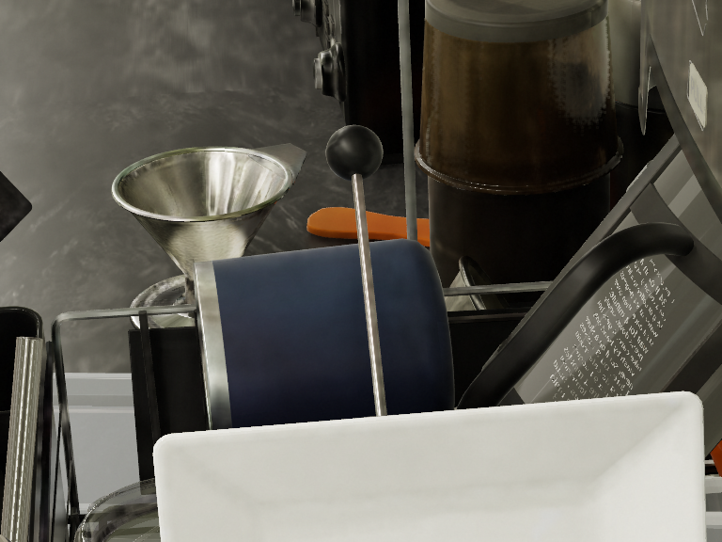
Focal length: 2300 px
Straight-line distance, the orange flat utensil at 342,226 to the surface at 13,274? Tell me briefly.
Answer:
0.21 meters or so.
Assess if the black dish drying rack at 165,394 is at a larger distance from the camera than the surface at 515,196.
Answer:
no
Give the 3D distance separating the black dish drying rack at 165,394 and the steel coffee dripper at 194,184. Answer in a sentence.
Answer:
It's about 0.37 meters.
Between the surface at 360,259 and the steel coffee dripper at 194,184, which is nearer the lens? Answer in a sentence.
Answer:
Pretty sure it's the surface at 360,259.
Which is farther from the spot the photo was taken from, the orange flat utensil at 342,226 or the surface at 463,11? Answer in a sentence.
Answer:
It would be the orange flat utensil at 342,226.
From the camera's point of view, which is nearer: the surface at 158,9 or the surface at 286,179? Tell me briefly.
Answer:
Closer: the surface at 286,179
